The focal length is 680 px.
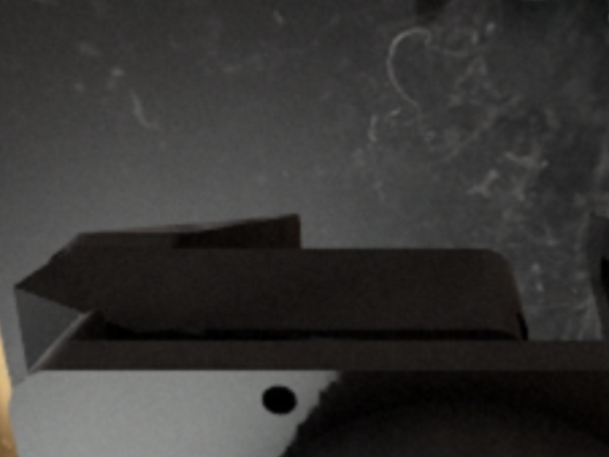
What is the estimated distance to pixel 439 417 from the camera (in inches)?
3.02

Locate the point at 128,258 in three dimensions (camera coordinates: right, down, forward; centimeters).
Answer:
(-2.4, 0.4, 10.9)

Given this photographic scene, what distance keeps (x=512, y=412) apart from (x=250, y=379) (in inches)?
1.17

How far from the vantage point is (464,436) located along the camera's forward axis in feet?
0.241

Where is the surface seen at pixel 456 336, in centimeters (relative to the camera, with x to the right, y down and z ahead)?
(1.9, 1.3, 8.2)

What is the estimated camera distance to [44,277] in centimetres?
10.7

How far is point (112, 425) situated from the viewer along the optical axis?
0.088 meters

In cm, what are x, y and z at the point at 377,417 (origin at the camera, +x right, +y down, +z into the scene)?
(0.9, 2.1, 8.0)

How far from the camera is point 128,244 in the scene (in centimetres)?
11.1

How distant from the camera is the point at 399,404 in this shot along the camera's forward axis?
80 mm

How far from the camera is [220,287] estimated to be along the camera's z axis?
0.334ft

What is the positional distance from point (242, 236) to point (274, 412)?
59mm

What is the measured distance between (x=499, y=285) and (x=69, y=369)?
0.052 metres

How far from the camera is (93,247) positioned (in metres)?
0.111

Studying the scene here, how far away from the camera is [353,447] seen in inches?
3.06

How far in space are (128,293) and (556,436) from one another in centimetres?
6.0
